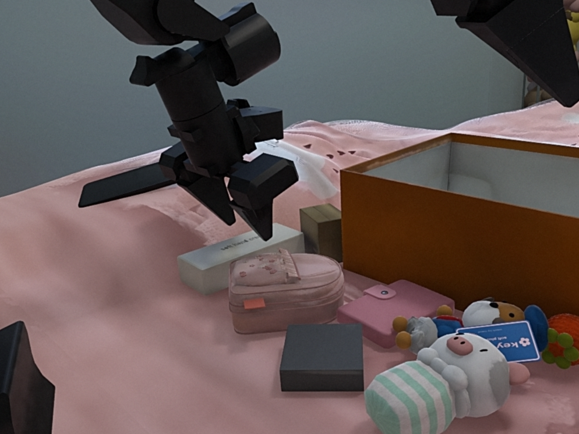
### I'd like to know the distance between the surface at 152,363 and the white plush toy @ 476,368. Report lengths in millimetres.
Best guess: 275 millimeters.

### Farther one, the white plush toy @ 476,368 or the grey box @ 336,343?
The grey box is the more distant one.

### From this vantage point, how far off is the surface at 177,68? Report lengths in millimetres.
Its depth is about 566 millimeters.

